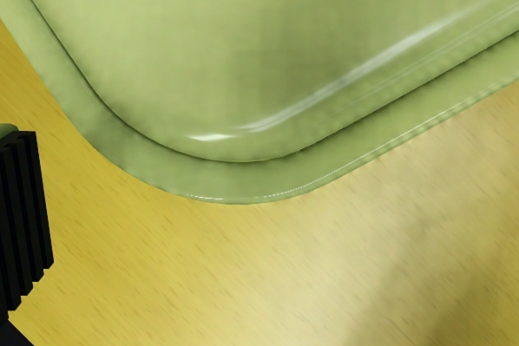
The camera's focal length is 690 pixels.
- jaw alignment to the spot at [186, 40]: Left by 0.9 inches, up by 0.7 inches
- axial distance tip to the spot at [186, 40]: 1.2 inches
